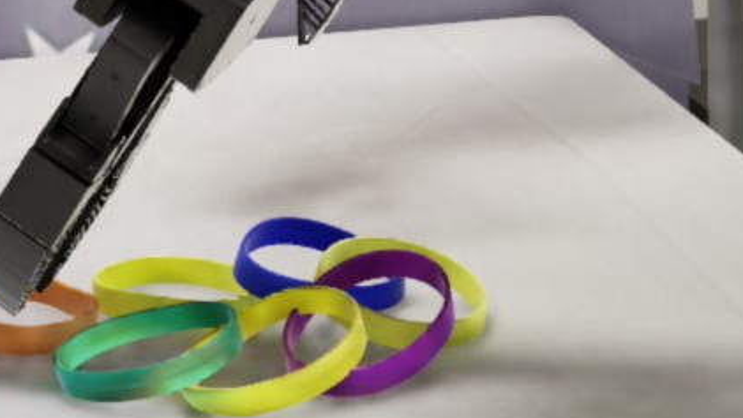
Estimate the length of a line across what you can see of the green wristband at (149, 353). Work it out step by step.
Physical size ~ 6.9 cm
Edge pixels: (58, 376), (241, 330)
Size in the image = sqrt((241 - 58)**2 + (376 - 330)**2) = 189 px
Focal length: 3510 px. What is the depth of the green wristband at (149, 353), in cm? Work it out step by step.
Depth = focal length * physical size / size in the image = 3510 * 6.9 / 189 = 128.1 cm
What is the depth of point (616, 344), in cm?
131.5
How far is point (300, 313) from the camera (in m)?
1.31
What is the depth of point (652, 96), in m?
1.67
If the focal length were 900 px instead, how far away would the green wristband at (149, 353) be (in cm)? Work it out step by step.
Depth = focal length * physical size / size in the image = 900 * 6.9 / 189 = 32.9 cm
